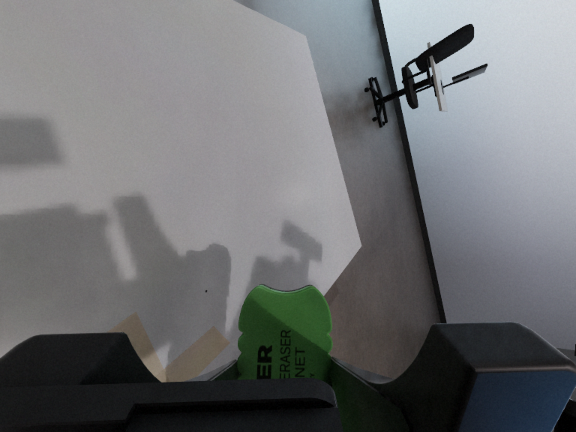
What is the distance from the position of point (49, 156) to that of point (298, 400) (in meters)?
0.19

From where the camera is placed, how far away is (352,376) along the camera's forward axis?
98 millimetres

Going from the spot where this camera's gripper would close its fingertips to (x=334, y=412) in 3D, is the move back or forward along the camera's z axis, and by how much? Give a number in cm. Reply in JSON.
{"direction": "back", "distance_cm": 10.9}

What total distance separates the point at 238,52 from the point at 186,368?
1.056 ft

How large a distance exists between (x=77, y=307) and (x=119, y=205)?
67mm

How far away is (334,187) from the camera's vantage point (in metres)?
0.42

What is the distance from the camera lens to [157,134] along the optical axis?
0.19 m

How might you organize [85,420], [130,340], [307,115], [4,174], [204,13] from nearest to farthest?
1. [85,420]
2. [4,174]
3. [130,340]
4. [204,13]
5. [307,115]

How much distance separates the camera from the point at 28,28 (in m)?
0.14

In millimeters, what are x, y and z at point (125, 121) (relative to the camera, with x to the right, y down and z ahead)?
(-119, -69, 177)

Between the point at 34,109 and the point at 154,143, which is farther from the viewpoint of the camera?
the point at 154,143

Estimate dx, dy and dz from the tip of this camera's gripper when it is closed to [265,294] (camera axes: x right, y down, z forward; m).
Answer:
(-0.010, -0.041, 0.002)

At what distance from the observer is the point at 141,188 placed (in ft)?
0.59

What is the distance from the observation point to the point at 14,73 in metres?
0.14

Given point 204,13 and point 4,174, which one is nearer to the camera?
point 4,174

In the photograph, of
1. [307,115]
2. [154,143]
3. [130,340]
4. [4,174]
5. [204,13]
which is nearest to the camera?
[4,174]

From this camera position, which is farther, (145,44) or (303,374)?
(145,44)

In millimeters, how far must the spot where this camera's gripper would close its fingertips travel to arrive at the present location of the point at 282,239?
164

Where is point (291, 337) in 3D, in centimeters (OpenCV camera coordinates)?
(0.2, 7.1, 14.0)

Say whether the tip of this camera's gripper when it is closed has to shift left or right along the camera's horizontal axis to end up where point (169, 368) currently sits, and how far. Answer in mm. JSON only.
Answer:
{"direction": "left", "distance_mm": 84}

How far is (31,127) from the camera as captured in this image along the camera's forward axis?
0.14m

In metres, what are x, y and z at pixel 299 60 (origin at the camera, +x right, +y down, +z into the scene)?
(0.019, -0.248, 0.384)

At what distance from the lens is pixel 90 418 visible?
32 mm

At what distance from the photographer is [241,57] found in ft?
0.92

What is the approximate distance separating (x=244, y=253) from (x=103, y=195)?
127mm

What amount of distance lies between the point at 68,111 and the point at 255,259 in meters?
0.19

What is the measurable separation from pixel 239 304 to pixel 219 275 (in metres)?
0.04
